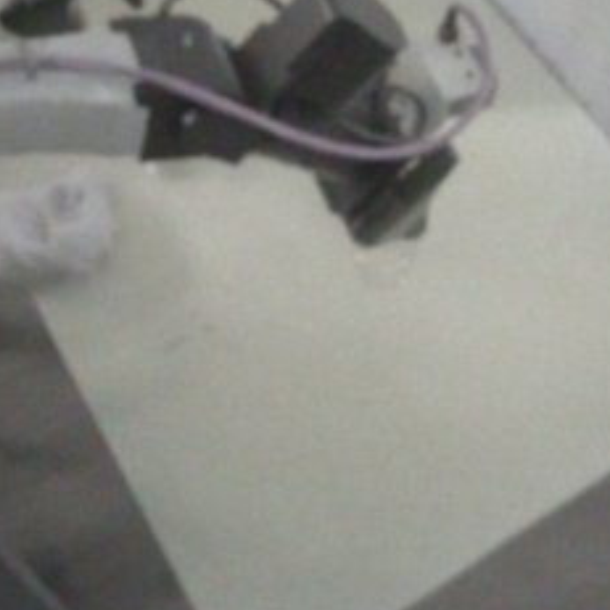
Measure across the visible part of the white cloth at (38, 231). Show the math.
Physical size ≈ 8.0 cm
Endpoints: (27, 187), (50, 274)
Apparent size = √((50 - 27)² + (274 - 187)²) = 90 px
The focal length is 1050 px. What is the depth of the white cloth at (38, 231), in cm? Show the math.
Depth = focal length · physical size / apparent size = 1050 · 8.0 / 90 = 93.3 cm
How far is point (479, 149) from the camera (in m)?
1.09
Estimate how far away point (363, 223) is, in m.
0.77
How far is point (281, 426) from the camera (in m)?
0.91
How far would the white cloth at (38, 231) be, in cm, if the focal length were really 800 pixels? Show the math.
Depth = focal length · physical size / apparent size = 800 · 8.0 / 90 = 71.1 cm
